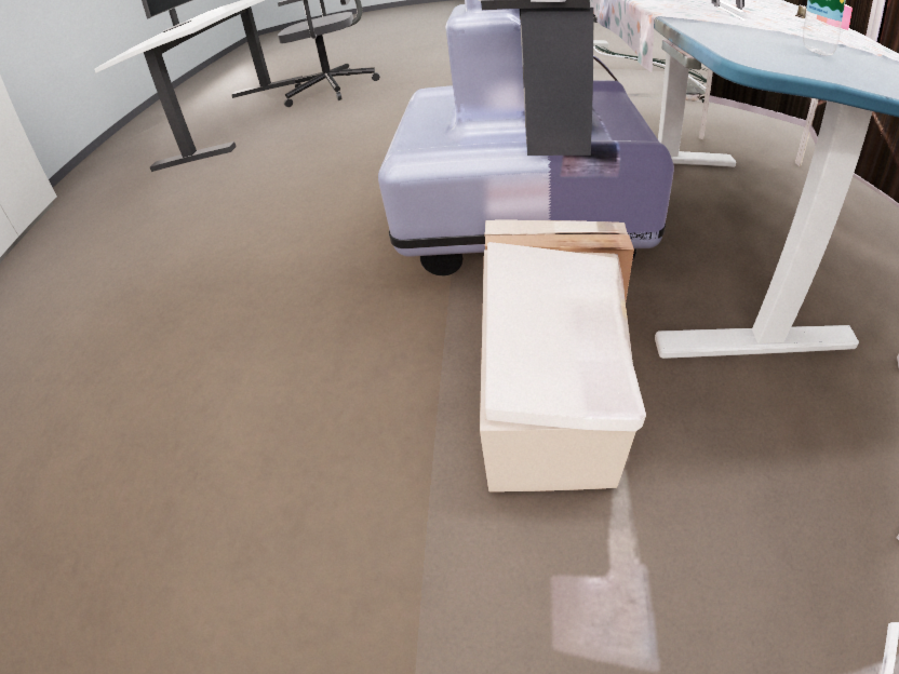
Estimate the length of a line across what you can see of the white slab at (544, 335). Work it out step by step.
Real span ≈ 24.3 cm
Edges: (486, 335), (626, 337)
Span in the image = √((626 − 486)² + (337 − 335)²) = 140 px
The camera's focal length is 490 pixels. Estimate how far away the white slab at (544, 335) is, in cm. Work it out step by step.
Distance from the camera = focal length × real span / span in the image = 490 × 24.3 / 140 = 85.0 cm
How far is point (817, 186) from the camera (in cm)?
74.9
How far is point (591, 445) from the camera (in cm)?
78.5
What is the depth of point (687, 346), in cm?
109.0
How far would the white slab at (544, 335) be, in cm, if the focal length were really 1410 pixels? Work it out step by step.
Distance from the camera = focal length × real span / span in the image = 1410 × 24.3 / 140 = 244.7 cm
